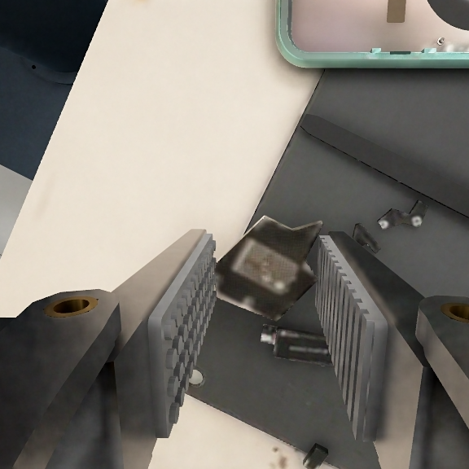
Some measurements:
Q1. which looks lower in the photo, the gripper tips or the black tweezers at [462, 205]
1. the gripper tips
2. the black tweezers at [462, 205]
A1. 1

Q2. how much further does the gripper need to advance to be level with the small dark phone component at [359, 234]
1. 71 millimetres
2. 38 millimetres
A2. 2

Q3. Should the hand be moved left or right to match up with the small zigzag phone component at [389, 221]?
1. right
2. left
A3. 1

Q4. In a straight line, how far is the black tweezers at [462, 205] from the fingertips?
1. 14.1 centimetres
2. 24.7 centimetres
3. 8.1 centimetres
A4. 3

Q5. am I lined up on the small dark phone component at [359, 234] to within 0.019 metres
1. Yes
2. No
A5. 2

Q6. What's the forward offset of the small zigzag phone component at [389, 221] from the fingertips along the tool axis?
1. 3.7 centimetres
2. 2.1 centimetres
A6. 1

